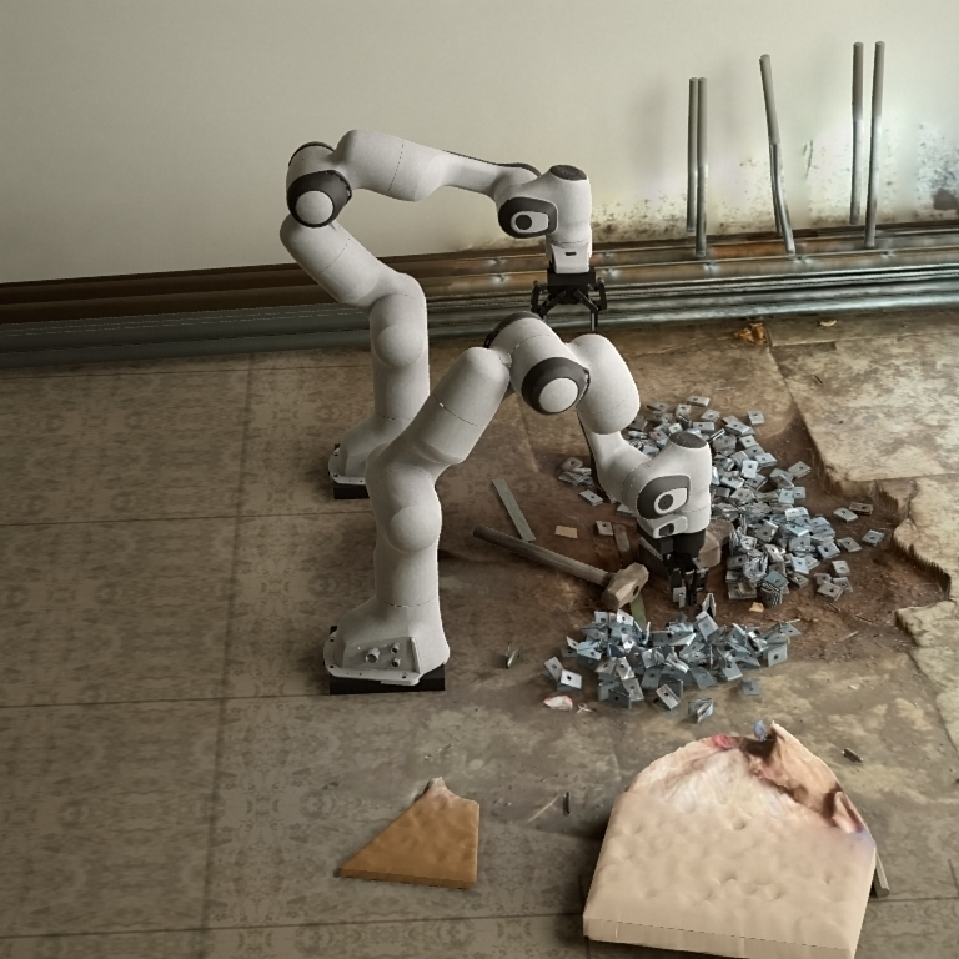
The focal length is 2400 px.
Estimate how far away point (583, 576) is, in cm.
450.8
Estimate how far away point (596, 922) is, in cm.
365.2
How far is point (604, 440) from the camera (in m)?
4.284
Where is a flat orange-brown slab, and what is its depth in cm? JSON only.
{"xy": [412, 842], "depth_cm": 386.1}
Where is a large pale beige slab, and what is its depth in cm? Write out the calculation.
Location: (746, 807)
Endpoints: (608, 821), (875, 854)
Span in the image = √((875 − 608)² + (854 − 821)²) = 269 px
True span ≈ 42.2 cm
Depth = focal length × true span / span in the image = 2400 × 42.2 / 269 = 376.5 cm
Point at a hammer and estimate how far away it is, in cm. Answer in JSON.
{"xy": [621, 587], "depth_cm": 444.4}
